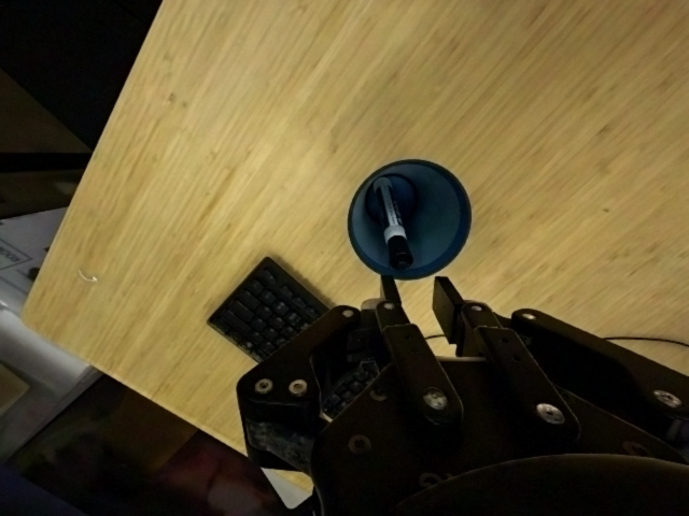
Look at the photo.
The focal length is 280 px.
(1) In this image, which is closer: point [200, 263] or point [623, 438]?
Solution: Point [623, 438].
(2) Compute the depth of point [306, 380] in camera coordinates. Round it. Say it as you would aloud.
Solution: Eight centimetres.
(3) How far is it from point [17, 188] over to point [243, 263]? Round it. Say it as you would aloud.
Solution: Eighty centimetres.
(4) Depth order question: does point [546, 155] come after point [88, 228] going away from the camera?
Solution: No.
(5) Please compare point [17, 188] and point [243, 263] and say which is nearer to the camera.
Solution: Point [243, 263].
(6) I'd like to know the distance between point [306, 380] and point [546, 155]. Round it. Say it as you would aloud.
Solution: Thirty-three centimetres.
